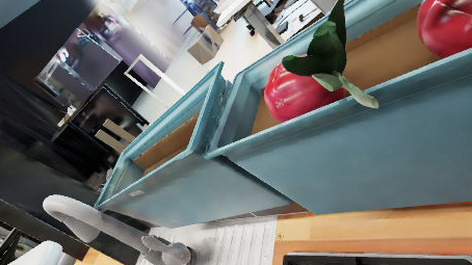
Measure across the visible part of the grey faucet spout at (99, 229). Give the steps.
True size ≈ 15.1 cm
Edge pixels: (43, 202), (146, 252)
Size in the image = sqrt((146 - 43)^2 + (252 - 202)^2) = 114 px
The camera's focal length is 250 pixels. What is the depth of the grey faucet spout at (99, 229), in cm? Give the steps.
Depth = focal length * true size / size in the image = 250 * 15.1 / 114 = 33.1 cm
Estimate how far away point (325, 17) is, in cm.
18.1
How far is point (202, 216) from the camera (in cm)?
30.9
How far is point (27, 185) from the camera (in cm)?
43.2
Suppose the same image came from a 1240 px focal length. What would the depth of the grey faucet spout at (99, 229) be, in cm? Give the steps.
Depth = focal length * true size / size in the image = 1240 * 15.1 / 114 = 164.2 cm
